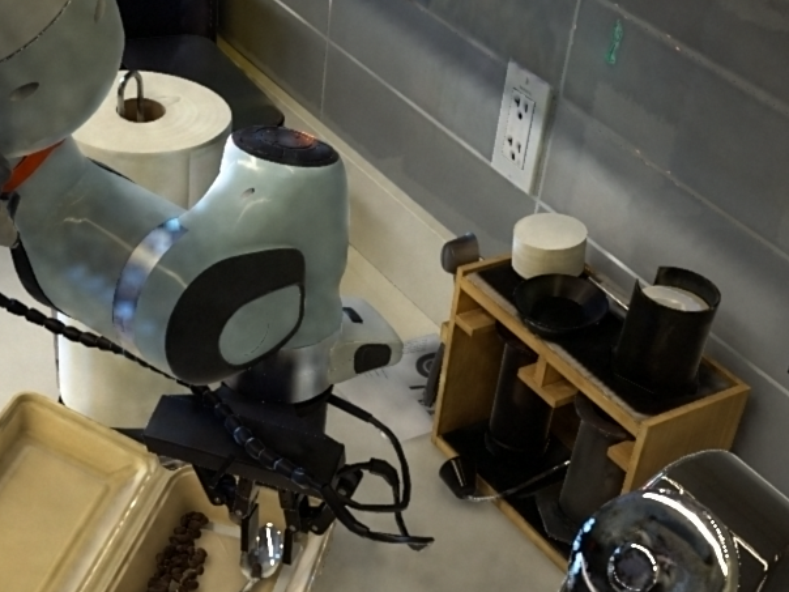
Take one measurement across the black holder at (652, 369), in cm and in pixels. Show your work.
True size ≈ 10.9 cm
Opposite edges: (646, 398), (679, 268)
Size in the image = √((679 − 646)² + (398 − 268)²) = 134 px
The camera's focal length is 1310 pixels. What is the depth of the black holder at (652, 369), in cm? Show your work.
Distance = focal length × true size ÷ size in the image = 1310 × 10.9 ÷ 134 = 106.6 cm
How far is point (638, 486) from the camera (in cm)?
106.5
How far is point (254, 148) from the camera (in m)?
0.802
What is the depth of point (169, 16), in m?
1.437
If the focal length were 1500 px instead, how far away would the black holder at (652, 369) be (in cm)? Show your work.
Distance = focal length × true size ÷ size in the image = 1500 × 10.9 ÷ 134 = 122.0 cm
